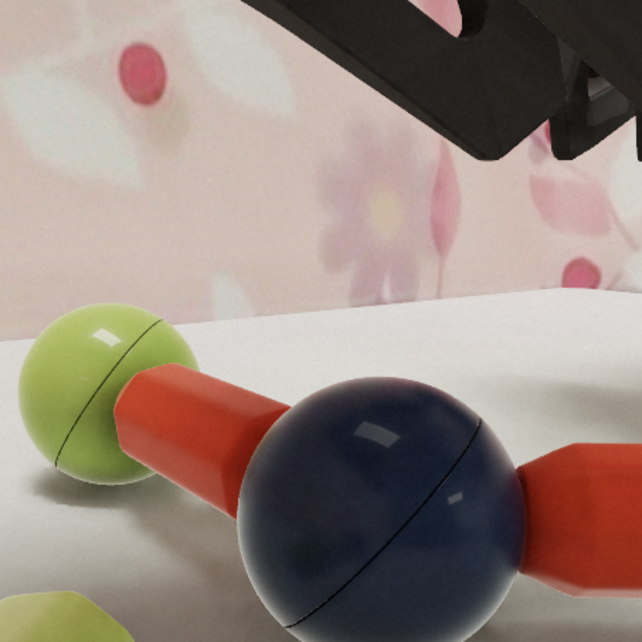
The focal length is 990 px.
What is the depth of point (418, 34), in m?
0.120
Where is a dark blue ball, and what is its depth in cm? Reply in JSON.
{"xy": [432, 554], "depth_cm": 10.4}
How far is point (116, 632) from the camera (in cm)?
9.4
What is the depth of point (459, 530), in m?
0.105
